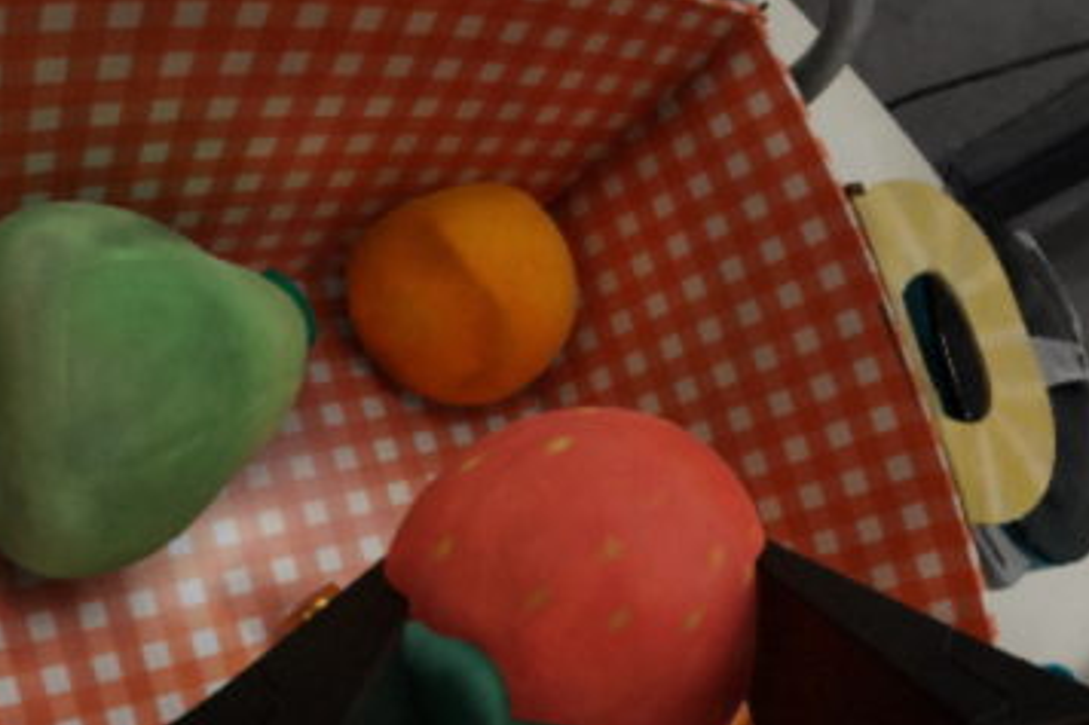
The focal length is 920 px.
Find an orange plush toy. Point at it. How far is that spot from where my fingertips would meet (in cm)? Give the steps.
Where the fingertips would meet: pixel (571, 587), depth ≈ 11.1 cm
Orange plush toy: pixel (432, 298), depth ≈ 19.6 cm
Forward = object depth - fingertip depth = 19.6 - 11.1 = 8.5 cm
Right of the fingertips ≈ -2.0 cm
Down from the fingertips ≈ -5.2 cm
Total distance = sqrt(forward^2 + right^2 + down^2) = sqrt(8.5^2 + (-2.0)^2 + (-5.2)^2) = 10.2 cm
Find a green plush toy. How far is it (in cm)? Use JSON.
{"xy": [148, 386], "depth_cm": 13.0}
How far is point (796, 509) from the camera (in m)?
0.192
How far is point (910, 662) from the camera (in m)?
0.069
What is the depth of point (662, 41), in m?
0.178
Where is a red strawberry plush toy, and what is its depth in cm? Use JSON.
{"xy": [613, 591], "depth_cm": 8.6}
